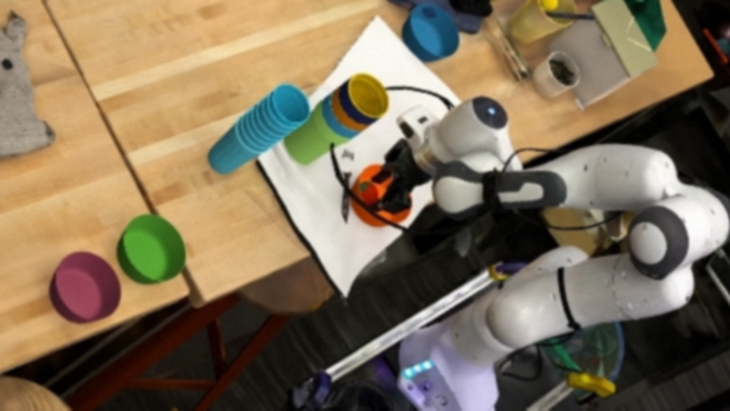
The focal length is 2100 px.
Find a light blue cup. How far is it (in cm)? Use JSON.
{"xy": [296, 109], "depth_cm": 358.8}
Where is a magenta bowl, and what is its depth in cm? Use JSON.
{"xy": [74, 295], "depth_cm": 341.0}
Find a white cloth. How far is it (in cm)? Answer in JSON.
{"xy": [295, 186], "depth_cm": 378.5}
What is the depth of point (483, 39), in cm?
424.4
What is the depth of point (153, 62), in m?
3.726
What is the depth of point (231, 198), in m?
3.694
